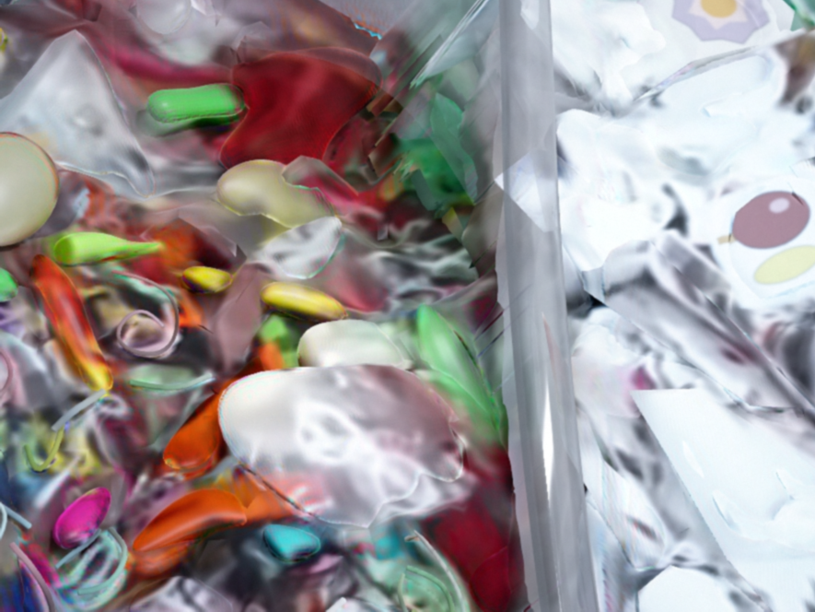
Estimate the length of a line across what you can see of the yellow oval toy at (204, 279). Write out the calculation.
True span ≈ 2.1 cm
Edges: (182, 279), (231, 279)
Apparent span = 231 - 182 = 49 px
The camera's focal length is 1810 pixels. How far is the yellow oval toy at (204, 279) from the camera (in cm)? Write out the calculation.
Depth = focal length · true span / apparent span = 1810 · 2.1 / 49 = 77.6 cm
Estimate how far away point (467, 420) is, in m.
0.720
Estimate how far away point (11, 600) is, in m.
0.641
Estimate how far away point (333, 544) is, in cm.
67.6
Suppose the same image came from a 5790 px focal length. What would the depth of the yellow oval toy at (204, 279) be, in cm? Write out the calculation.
Depth = focal length · true span / apparent span = 5790 · 2.1 / 49 = 248.1 cm
